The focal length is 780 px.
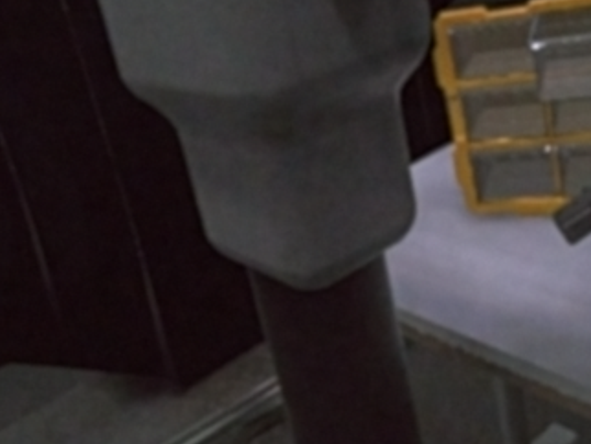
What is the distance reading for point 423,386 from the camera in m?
2.071

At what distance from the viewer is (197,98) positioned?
0.601 m

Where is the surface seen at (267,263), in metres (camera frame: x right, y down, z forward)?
(-0.024, 0.033, 0.670)

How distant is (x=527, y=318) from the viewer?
90.6 cm

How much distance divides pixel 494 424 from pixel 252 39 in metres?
1.565

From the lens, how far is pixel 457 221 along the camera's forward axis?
3.840 feet

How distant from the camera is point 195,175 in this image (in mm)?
717

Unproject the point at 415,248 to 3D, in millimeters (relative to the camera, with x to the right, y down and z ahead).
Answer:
(172, 36, 1122)

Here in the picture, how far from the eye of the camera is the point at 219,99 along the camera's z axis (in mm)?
572

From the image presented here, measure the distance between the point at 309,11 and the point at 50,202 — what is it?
1881 mm

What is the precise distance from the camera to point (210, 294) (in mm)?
2284

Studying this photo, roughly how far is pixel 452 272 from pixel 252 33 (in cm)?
59.9

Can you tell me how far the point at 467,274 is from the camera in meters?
1.025

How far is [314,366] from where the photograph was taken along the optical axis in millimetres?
728

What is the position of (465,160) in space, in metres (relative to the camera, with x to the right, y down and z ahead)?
(0.248, -0.091, 1.125)
